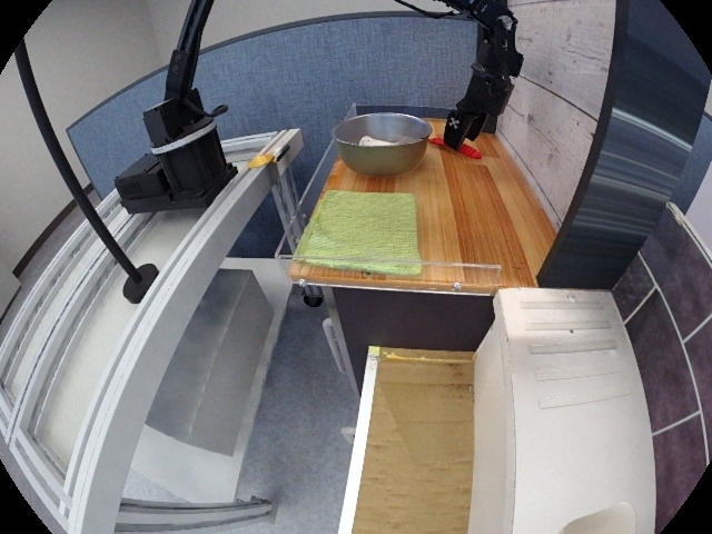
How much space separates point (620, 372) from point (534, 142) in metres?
0.26

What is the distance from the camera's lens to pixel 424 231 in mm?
242

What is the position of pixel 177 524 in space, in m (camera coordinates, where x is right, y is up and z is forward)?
(-0.220, -0.317, 0.185)

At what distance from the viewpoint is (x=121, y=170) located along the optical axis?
712 millimetres

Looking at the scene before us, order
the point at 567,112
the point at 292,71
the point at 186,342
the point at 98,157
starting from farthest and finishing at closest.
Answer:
the point at 98,157, the point at 292,71, the point at 186,342, the point at 567,112

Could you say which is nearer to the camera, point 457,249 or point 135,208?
point 457,249

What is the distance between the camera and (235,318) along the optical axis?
0.47 meters

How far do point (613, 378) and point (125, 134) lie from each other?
3.778 feet

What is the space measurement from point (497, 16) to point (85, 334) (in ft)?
2.03

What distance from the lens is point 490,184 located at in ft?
0.96

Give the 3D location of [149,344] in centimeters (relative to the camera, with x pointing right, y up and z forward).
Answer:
(-18.1, -6.8, 19.2)

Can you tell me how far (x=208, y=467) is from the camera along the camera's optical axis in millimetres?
395

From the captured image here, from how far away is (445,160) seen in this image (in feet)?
1.10

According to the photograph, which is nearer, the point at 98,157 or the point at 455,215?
the point at 455,215

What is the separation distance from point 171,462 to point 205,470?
3.53 inches

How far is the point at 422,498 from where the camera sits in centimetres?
18.5

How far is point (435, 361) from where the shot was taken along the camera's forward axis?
28.1 centimetres
